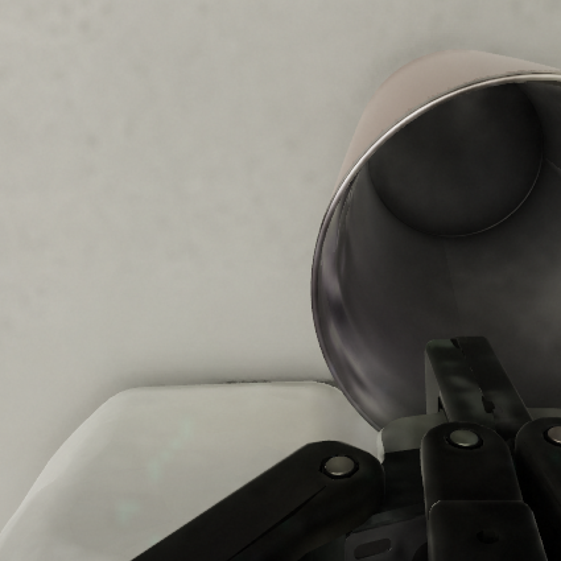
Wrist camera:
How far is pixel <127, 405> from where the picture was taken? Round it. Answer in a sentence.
Pixel <127, 405> sits 33cm from the camera.
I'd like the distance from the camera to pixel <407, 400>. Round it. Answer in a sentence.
Pixel <407, 400> has a depth from the camera of 21cm.
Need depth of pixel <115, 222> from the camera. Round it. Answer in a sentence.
Along the camera's viewing axis, pixel <115, 222> is 33cm out.
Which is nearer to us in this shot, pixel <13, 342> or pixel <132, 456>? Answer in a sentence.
Of pixel <13, 342> and pixel <132, 456>, the camera is closer to pixel <132, 456>.
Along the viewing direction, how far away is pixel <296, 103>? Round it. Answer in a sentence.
Judging by eye, pixel <296, 103> is 31cm from the camera.
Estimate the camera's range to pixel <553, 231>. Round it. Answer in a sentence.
Looking through the camera, pixel <553, 231> is about 27cm away.
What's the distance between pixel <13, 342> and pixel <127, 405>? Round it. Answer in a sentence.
Pixel <13, 342> and pixel <127, 405> are 6cm apart.
